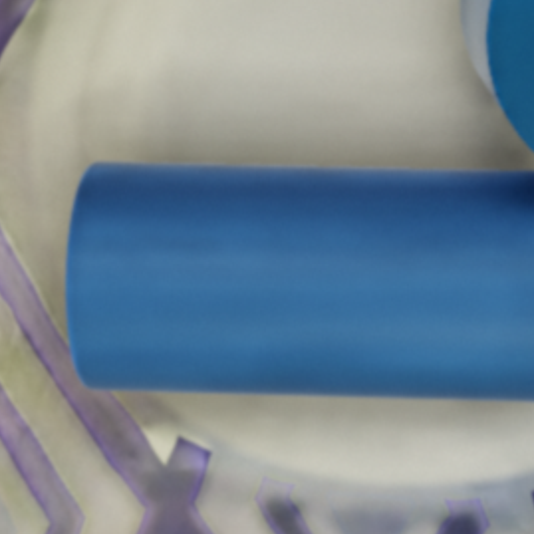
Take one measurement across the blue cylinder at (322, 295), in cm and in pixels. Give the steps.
True span ~ 2.8 cm
Opposite edges: (320, 397), (326, 166)
Apparent span = sqrt((326 - 320)**2 + (397 - 166)**2) = 231 px
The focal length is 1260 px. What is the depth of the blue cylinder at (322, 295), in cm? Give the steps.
Depth = focal length * true span / apparent span = 1260 * 2.8 / 231 = 15.3 cm
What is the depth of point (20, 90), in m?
0.160
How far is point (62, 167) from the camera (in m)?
0.167
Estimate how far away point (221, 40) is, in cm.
16.4
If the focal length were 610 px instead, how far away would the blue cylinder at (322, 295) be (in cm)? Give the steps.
Depth = focal length * true span / apparent span = 610 * 2.8 / 231 = 7.4 cm
